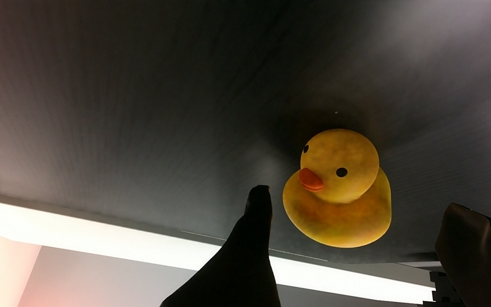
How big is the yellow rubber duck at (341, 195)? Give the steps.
True size ≈ 4.2 cm
Endpoints: (318, 242), (369, 141)
Size in pixels = √((369 − 318)² + (242 − 141)²) = 113 px
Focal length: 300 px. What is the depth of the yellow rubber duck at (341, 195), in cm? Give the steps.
Distance from the camera = focal length × true size / size in pixels = 300 × 4.2 / 113 = 11.2 cm
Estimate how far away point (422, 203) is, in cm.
18.1
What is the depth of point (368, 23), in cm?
7.3
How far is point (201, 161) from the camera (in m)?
0.17
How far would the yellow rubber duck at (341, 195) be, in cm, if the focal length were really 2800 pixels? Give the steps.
Distance from the camera = focal length × true size / size in pixels = 2800 × 4.2 / 113 = 104.1 cm
